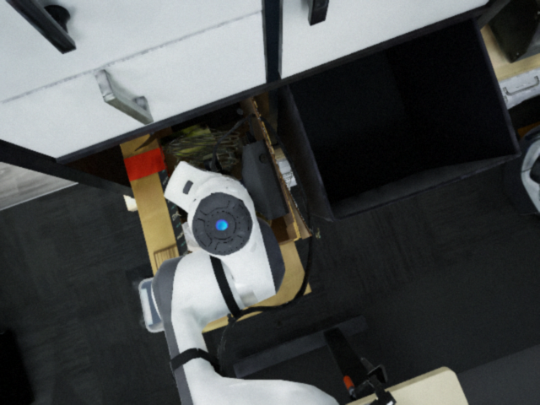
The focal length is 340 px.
Between the spot at x=340, y=187 and the counter drawer at pixel x=535, y=75, the more distant from the lens is the counter drawer at pixel x=535, y=75.
For the spot at x=124, y=386 versus the coil at pixel x=201, y=154, closer to the camera is the coil at pixel x=201, y=154.
The distance between the lens and the spot at x=314, y=126 is 854 mm.
From where the picture was taken, the spot at x=248, y=346 is about 1690 mm away.
